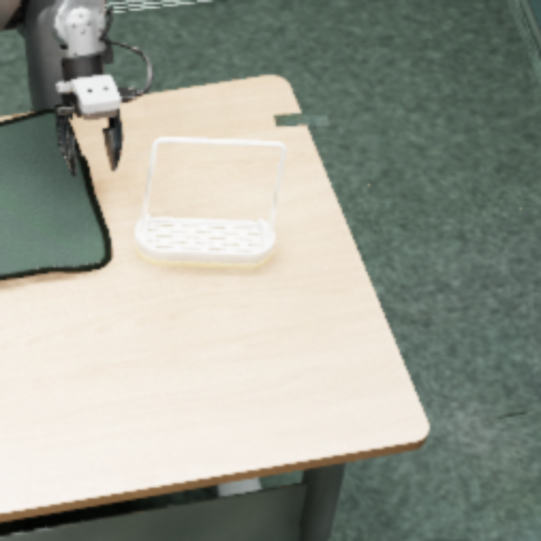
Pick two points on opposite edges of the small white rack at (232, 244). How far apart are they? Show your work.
Actual span ≈ 15.9 cm
Edge pixels: (143, 199), (277, 206)
Apparent span = √((277 - 143)² + (206 - 199)²) = 134 px
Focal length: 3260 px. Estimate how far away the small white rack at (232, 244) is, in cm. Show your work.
Depth = focal length · actual span / apparent span = 3260 · 15.9 / 134 = 386.8 cm
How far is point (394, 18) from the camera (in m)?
5.047
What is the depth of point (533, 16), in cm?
497.6
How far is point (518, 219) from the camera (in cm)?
480.0
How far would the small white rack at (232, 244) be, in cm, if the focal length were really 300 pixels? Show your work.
Depth = focal length · actual span / apparent span = 300 · 15.9 / 134 = 35.6 cm
